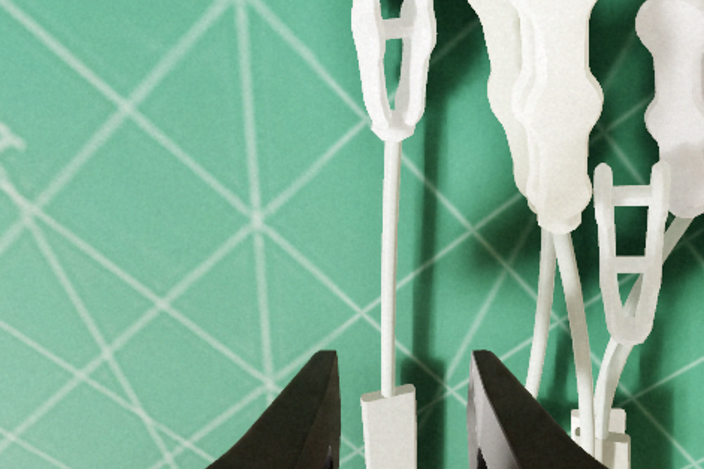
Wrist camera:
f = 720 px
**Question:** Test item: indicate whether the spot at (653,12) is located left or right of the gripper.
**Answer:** Right

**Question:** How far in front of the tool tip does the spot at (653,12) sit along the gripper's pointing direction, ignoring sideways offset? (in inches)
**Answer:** Approx. 0.5 inches

